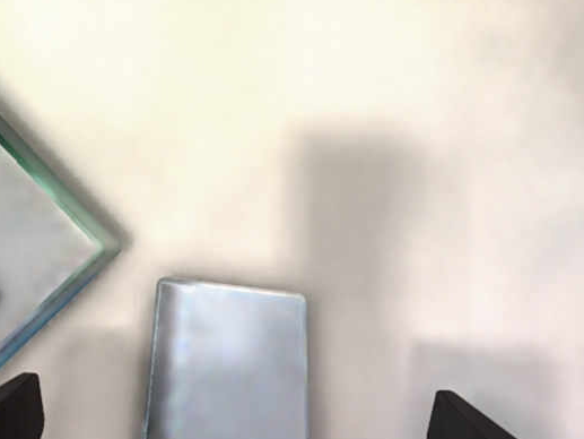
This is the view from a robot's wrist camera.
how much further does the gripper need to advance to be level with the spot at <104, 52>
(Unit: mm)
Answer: I'd say 67 mm.
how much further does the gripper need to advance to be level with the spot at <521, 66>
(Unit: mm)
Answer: I'd say 71 mm.
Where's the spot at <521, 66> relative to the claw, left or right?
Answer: It's right for the spot at <521, 66>.
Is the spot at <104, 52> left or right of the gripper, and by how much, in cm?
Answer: Roughly 4.0 cm left.
